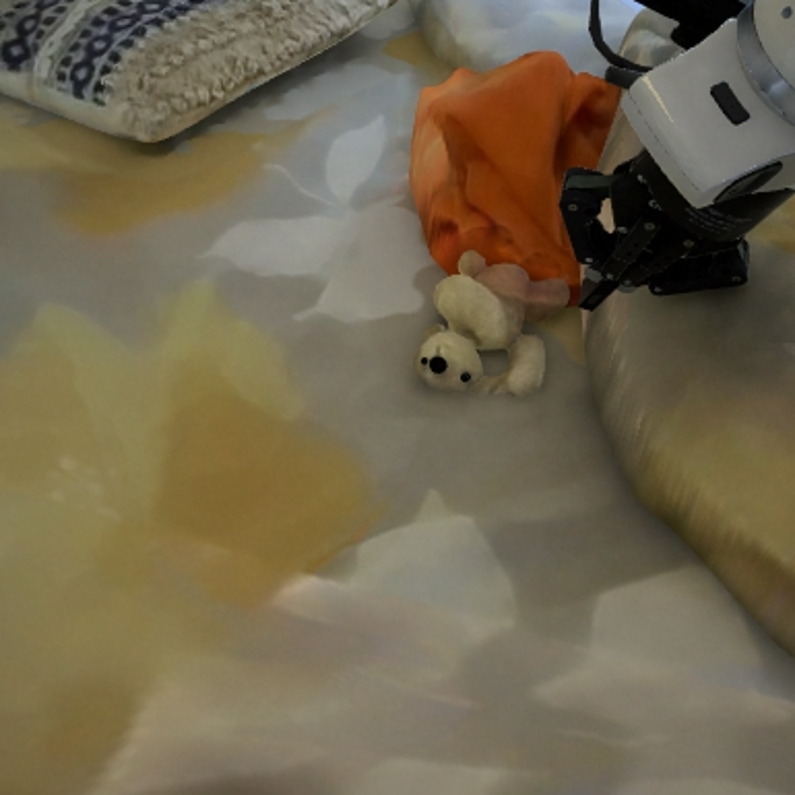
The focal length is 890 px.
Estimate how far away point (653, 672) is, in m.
0.492
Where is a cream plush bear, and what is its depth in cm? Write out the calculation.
Location: (467, 302)
Edges: (442, 315), (544, 349)
Size in the image = √((544 - 442)² + (349 - 315)²) = 108 px
True size ≈ 8.7 cm
Distance from the camera = focal length · true size / size in the image = 890 · 8.7 / 108 = 71.7 cm
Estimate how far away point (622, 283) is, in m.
0.560
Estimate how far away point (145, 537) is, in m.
0.562
